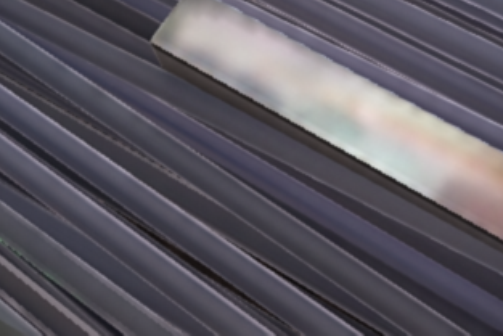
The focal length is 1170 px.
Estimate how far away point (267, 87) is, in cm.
39.1
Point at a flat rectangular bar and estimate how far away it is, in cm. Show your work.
Pixel: (495, 214)
Opposite edges: (367, 178), (409, 101)
Apparent size = √((409 - 367)² + (178 - 101)²) = 88 px
Real size ≈ 2.9 cm
Depth = focal length × real size / apparent size = 1170 × 2.9 / 88 = 38.6 cm
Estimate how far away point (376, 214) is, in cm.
40.6
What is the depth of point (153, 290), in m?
0.400
